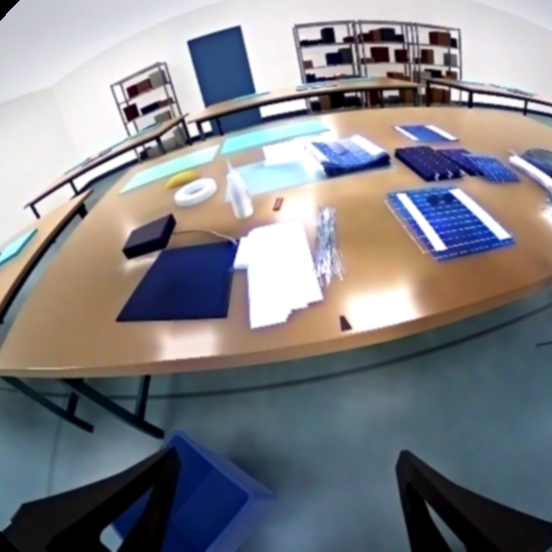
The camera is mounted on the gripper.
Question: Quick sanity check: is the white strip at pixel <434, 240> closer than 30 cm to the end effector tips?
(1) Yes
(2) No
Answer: (2)

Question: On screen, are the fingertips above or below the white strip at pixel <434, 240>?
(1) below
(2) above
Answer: (1)

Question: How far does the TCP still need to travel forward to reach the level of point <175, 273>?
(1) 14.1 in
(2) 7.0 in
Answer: (1)

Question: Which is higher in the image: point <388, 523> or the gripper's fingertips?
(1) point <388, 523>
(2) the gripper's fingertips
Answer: (2)

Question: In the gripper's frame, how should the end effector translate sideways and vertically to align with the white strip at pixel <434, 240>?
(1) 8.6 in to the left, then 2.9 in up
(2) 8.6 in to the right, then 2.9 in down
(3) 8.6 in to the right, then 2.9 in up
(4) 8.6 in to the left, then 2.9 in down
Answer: (3)

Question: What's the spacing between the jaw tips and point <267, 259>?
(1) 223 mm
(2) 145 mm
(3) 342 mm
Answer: (3)

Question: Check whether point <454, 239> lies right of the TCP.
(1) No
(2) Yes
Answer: (2)

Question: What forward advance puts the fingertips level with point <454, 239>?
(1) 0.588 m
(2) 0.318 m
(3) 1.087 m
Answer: (2)

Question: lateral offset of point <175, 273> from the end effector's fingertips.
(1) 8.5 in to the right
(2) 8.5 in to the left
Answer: (2)

